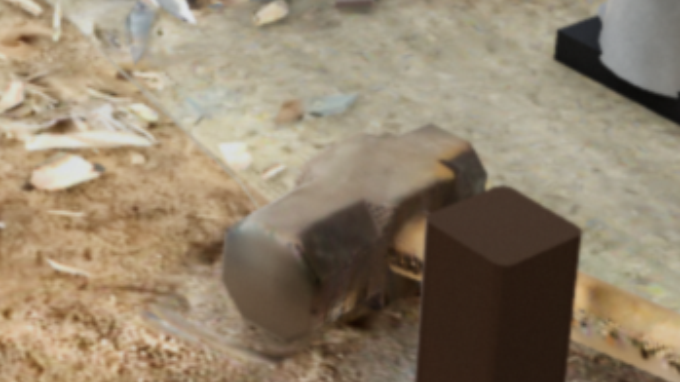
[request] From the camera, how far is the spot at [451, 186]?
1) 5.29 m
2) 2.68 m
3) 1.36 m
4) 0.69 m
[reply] 3) 1.36 m
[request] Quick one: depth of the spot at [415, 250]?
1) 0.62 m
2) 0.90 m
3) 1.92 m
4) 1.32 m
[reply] 4) 1.32 m
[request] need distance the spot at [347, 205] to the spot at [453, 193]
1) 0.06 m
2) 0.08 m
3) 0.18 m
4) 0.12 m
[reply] 2) 0.08 m
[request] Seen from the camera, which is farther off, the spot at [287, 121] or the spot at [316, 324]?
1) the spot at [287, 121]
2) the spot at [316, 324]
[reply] 1) the spot at [287, 121]
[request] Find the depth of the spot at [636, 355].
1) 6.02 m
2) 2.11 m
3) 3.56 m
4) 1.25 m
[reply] 4) 1.25 m
